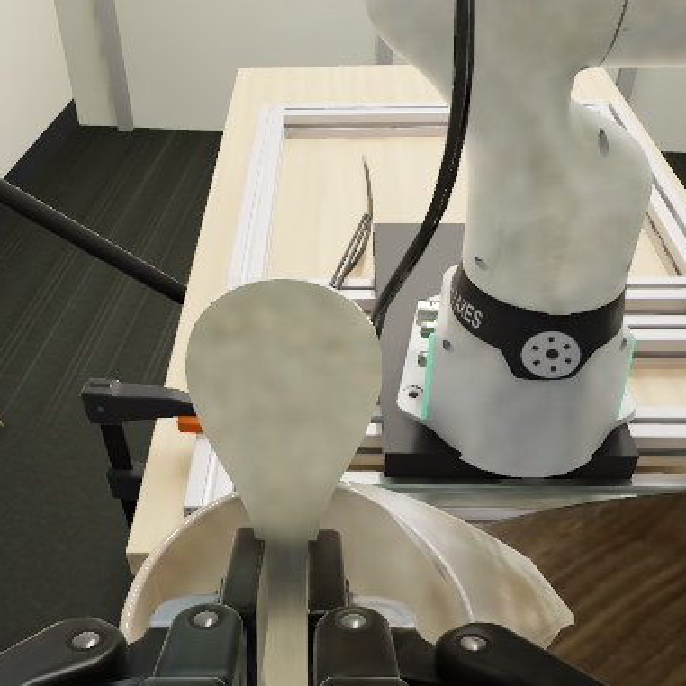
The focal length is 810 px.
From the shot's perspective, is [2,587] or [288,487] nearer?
[288,487]

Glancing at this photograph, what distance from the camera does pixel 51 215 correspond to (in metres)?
0.790

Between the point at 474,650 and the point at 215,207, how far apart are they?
0.941 metres

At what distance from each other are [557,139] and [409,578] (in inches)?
12.27

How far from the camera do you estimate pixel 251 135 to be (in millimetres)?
1179

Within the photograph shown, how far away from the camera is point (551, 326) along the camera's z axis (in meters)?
0.524

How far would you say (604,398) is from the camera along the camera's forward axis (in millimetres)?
592

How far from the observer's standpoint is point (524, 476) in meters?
0.594

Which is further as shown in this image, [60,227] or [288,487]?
[60,227]

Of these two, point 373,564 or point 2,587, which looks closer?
point 373,564

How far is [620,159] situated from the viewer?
1.562ft

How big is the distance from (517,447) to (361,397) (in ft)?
1.468

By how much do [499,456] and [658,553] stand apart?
280mm

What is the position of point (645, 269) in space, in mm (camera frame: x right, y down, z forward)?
(334, -81, 910)

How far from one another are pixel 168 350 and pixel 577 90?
115.1 centimetres

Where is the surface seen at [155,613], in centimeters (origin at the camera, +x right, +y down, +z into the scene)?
(-3.3, 4.8, 14.1)

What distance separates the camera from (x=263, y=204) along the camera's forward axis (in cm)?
95.1

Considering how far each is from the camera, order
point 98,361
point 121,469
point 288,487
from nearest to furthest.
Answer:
point 288,487, point 121,469, point 98,361

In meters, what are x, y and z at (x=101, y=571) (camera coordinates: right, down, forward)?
(-0.455, 0.431, 1.491)

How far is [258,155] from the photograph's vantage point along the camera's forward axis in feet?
3.439

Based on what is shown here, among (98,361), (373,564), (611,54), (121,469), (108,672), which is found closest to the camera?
(108,672)

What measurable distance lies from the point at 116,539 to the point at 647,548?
1.391m

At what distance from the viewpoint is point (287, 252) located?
93.9cm
